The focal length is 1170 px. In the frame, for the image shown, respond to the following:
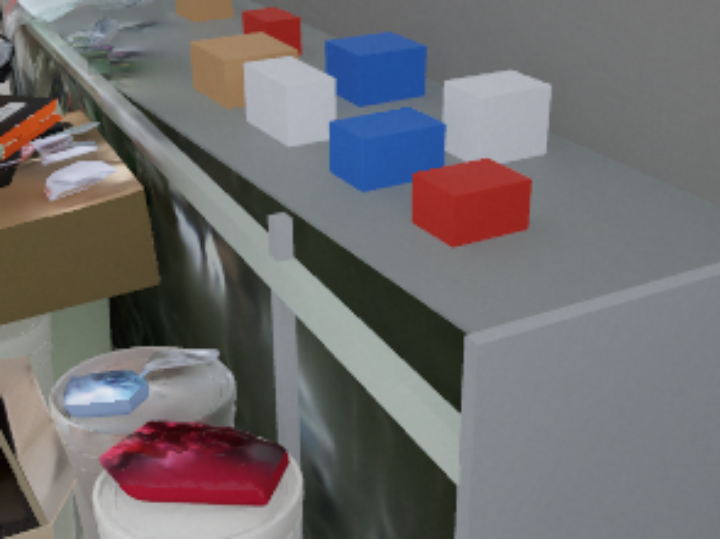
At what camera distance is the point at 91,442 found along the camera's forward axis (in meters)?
1.963

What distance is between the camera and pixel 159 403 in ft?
6.792

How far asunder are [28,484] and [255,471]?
396 mm

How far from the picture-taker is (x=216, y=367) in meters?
2.182

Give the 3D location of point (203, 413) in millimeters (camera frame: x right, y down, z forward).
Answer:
(-276, 252, 2034)

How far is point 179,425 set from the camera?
1.902m

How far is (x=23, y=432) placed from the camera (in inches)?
77.93

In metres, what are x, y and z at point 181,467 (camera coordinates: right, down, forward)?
(-0.277, 0.305, 1.786)

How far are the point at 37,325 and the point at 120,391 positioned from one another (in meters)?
0.397

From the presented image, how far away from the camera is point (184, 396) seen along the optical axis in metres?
2.093

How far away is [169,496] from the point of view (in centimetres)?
175.3

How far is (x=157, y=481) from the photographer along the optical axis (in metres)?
1.763

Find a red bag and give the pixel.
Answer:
[140, 459]
